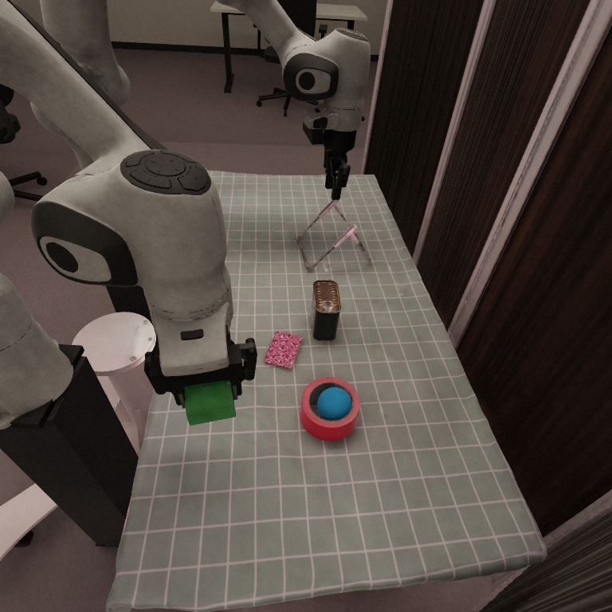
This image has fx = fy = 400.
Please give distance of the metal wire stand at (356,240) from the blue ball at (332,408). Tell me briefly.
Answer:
Around 449 millimeters, point to point.
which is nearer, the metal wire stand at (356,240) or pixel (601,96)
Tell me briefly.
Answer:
Should be pixel (601,96).
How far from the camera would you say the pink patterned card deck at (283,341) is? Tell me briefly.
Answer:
It's 825 millimeters away.
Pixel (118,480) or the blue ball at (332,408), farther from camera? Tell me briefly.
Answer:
I'd go with pixel (118,480).
